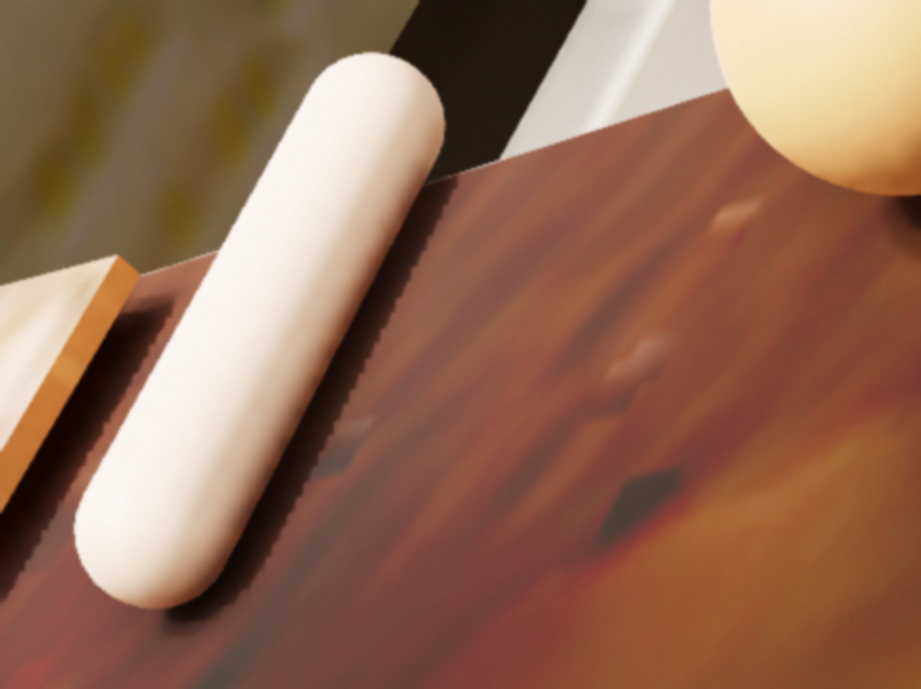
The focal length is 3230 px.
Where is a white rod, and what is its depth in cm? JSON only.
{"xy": [288, 321], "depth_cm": 44.3}
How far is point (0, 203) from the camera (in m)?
0.680
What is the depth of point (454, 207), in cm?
46.4
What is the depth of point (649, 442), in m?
0.384
